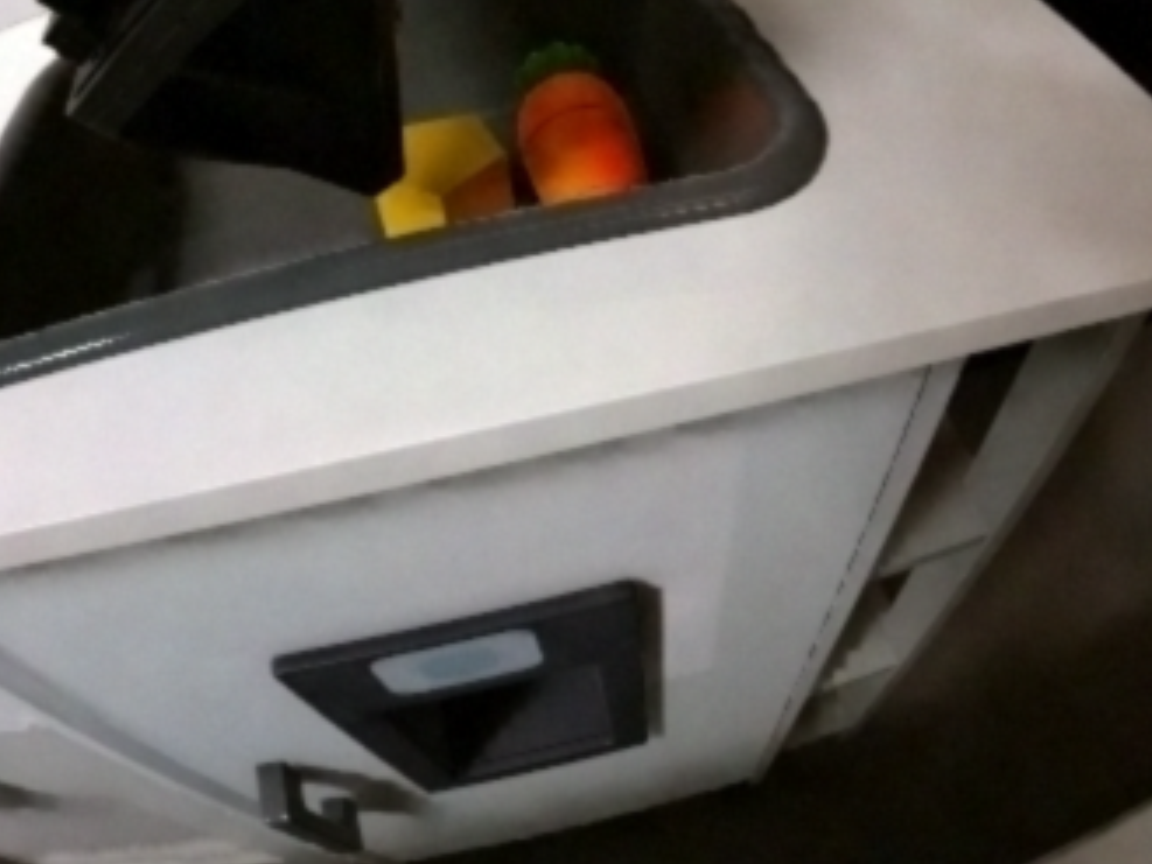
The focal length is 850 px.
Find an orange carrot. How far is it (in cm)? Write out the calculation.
Position in the image: (565, 152)
Edges: (518, 134), (622, 108)
Size in pixels = √((622 − 518)² + (134 − 108)²) = 107 px
Actual size ≈ 3.3 cm
Depth = focal length × actual size ÷ size in pixels = 850 × 3.3 ÷ 107 = 26.2 cm
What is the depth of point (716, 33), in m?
0.235
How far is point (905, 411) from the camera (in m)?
0.209
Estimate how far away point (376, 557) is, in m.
0.190
